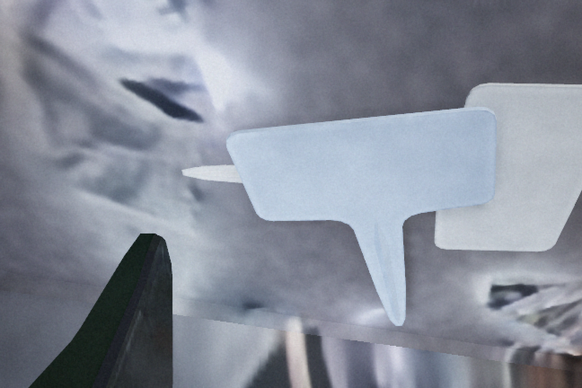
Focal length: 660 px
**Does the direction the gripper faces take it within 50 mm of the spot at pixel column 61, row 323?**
no

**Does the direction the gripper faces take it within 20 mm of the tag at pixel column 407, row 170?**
yes

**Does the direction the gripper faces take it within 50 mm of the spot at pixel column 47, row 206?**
no

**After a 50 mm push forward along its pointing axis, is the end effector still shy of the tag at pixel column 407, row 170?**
no

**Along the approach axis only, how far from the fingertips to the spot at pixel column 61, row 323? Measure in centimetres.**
about 3.8 cm

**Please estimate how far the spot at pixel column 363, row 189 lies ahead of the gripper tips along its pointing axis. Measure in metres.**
about 0.031 m

